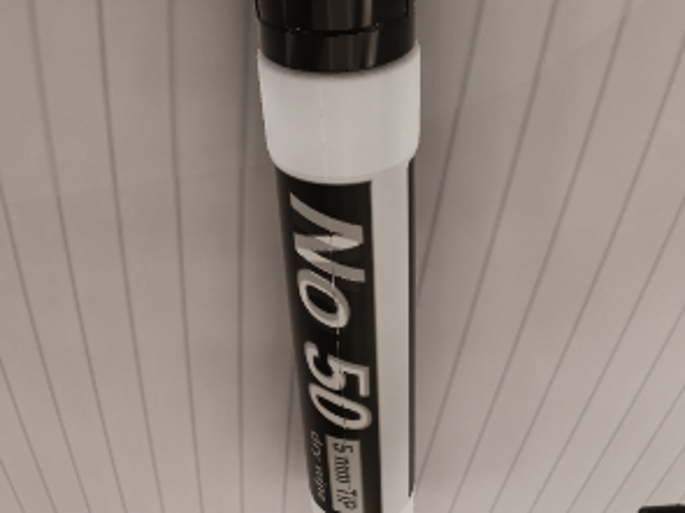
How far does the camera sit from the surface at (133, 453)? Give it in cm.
13.5 centimeters
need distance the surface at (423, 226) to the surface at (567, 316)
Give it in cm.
2.9 centimeters
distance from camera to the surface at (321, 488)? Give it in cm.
11.3 centimeters
